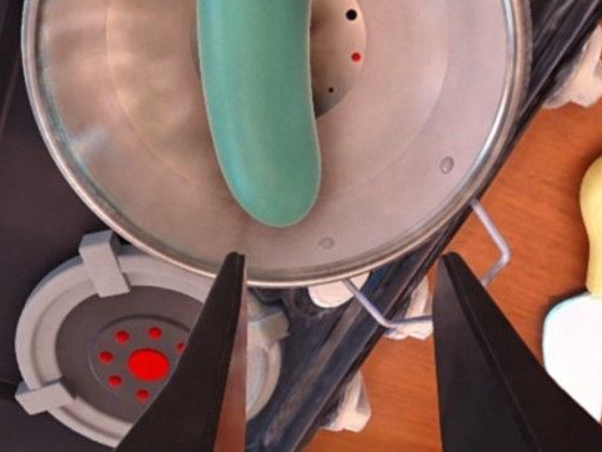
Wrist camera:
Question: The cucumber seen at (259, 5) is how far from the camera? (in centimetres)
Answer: Roughly 12.0 centimetres

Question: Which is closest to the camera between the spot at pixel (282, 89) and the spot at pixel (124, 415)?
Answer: The spot at pixel (282, 89)

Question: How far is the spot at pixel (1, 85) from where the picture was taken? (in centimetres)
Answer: Roughly 16.2 centimetres

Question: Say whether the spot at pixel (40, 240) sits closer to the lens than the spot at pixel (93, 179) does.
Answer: No

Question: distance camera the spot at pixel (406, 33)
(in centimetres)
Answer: Roughly 14.8 centimetres

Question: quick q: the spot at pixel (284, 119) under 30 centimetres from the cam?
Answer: Yes

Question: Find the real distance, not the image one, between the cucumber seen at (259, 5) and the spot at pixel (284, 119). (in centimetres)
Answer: Roughly 2.3 centimetres

